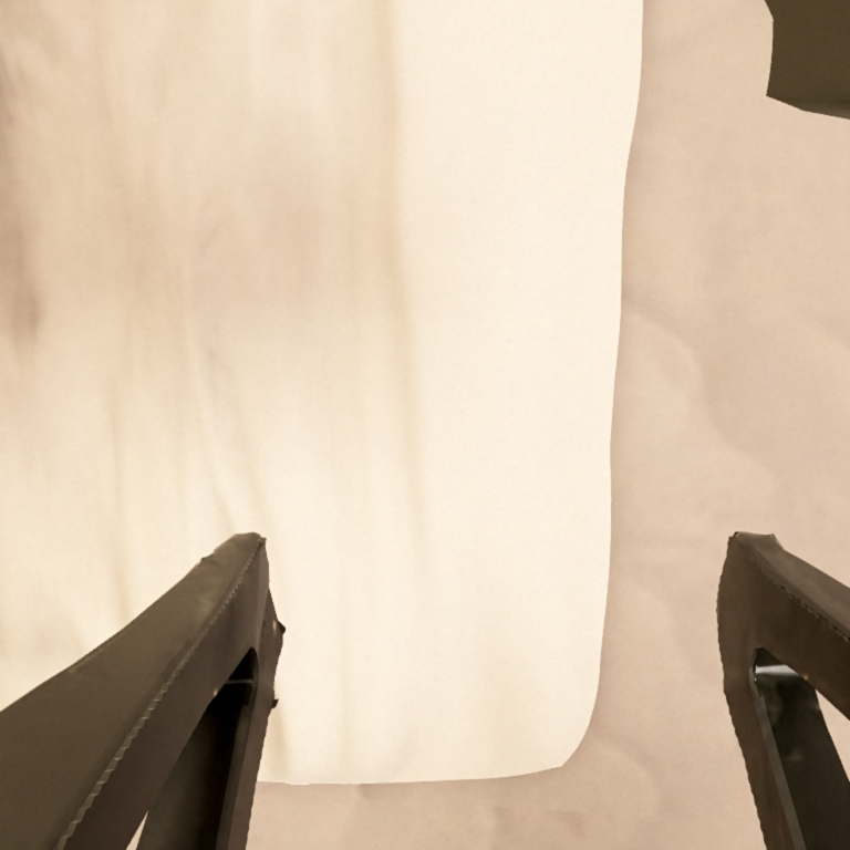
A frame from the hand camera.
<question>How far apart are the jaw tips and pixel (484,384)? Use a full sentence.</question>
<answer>Measured from the fingertips, pixel (484,384) is 128 mm away.</answer>
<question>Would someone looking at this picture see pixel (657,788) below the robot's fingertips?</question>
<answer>Yes.</answer>
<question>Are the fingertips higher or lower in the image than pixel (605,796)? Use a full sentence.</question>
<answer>The fingertips are higher in the image.</answer>
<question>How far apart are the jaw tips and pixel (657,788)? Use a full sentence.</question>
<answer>Measured from the fingertips, pixel (657,788) is 223 mm away.</answer>
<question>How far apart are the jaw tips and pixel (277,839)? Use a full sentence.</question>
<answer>Measured from the fingertips, pixel (277,839) is 252 mm away.</answer>
